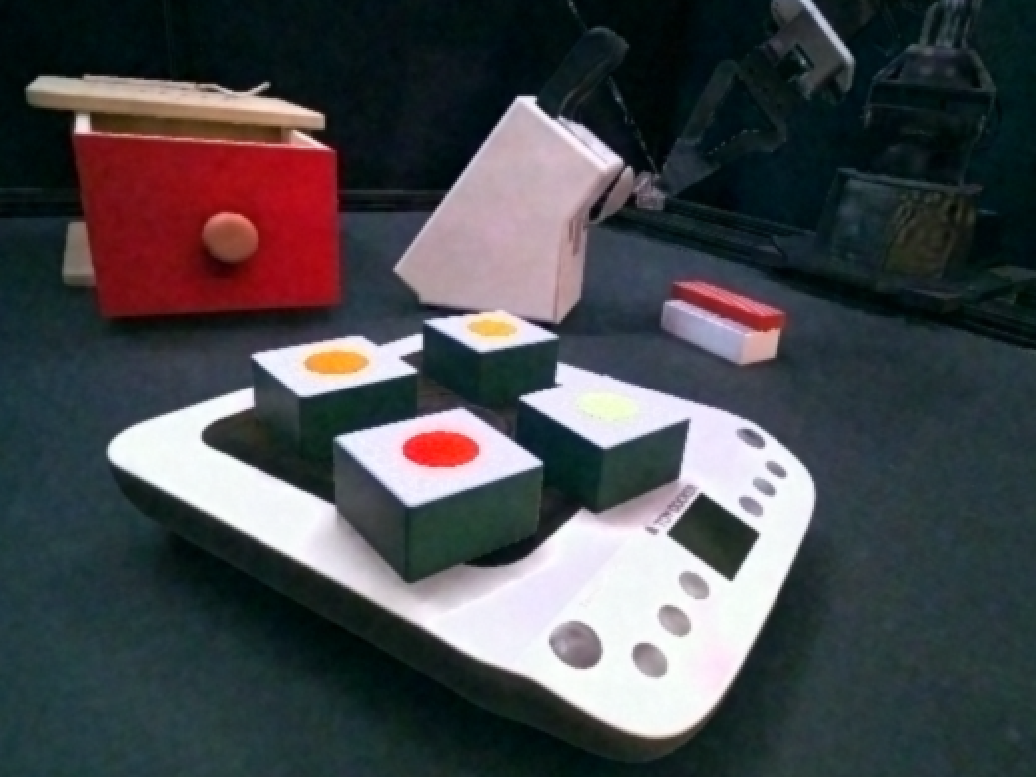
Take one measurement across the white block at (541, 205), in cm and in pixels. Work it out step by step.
Physical size ~ 13.2 cm
Opposite edges: (468, 309), (592, 134)
Size in pixels = sqrt((592 - 468)**2 + (309 - 134)**2) = 214 px
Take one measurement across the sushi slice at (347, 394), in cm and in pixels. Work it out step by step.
Physical size ~ 5.0 cm
Opposite edges: (255, 411), (416, 383)
Size in pixels = sqrt((416 - 255)**2 + (411 - 383)**2) = 163 px
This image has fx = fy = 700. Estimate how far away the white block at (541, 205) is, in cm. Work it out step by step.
Depth = focal length * physical size / size in pixels = 700 * 13.2 / 214 = 43.2 cm
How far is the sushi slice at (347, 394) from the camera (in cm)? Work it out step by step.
Depth = focal length * physical size / size in pixels = 700 * 5.0 / 163 = 21.5 cm
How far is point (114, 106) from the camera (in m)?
0.388
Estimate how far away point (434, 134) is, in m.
0.785
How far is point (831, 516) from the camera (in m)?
0.271
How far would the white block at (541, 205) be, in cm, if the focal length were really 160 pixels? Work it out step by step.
Depth = focal length * physical size / size in pixels = 160 * 13.2 / 214 = 9.9 cm
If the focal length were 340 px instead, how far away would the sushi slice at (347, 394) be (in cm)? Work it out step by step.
Depth = focal length * physical size / size in pixels = 340 * 5.0 / 163 = 10.4 cm
